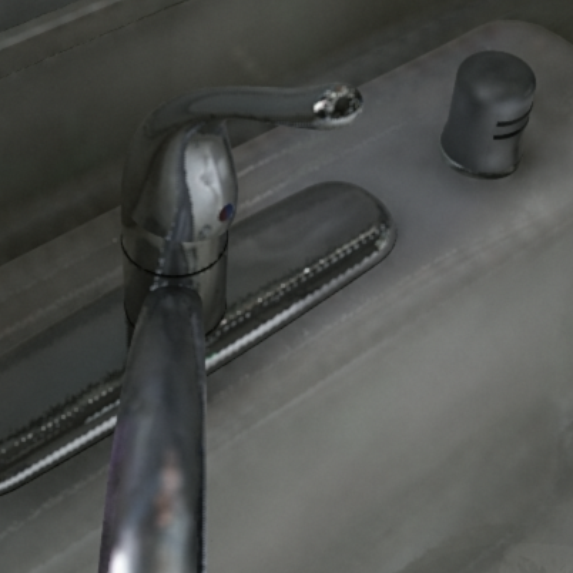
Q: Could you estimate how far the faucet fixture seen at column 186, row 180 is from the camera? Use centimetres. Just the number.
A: 43.4
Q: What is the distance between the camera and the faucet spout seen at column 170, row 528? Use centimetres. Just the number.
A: 30.5
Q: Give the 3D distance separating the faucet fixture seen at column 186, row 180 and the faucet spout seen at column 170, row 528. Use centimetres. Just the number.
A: 16.6
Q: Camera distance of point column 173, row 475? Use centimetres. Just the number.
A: 32.2
